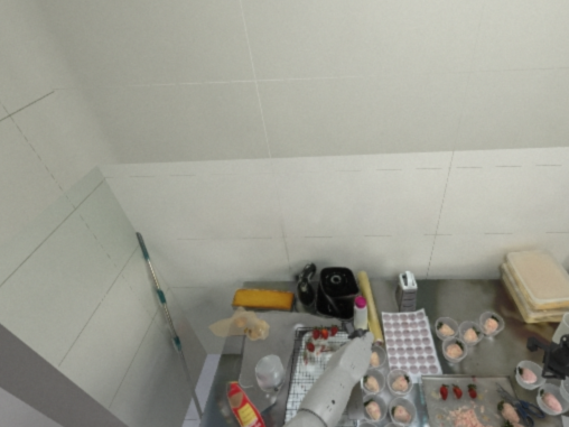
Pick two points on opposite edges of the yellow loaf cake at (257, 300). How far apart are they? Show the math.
Physical span ≈ 30.5 cm
Edge pixels: (233, 299), (294, 302)
Span in the image = √((294 - 233)² + (302 - 299)²) = 61 px
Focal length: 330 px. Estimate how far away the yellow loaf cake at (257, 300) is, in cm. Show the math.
Distance from the camera = focal length · physical span / span in the image = 330 · 30.5 / 61 = 165.0 cm
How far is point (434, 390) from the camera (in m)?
1.27
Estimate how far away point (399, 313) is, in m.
1.54
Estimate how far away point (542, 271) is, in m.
1.44
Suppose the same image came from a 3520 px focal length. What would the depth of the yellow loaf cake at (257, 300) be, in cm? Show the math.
Distance from the camera = focal length · physical span / span in the image = 3520 · 30.5 / 61 = 1760.0 cm
